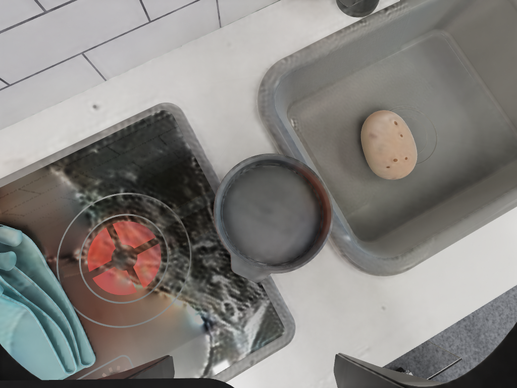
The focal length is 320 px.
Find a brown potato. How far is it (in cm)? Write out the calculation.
Pixel: (398, 158)
Edge pixels: (377, 111), (399, 178)
Span in the image = sqrt((399 - 377)**2 + (178 - 111)**2) = 71 px
Physical span ~ 6.2 cm
Depth = focal length * physical span / span in the image = 320 * 6.2 / 71 = 27.9 cm
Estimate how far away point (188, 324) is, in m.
0.21
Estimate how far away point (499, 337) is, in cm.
83.8
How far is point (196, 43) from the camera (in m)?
0.25
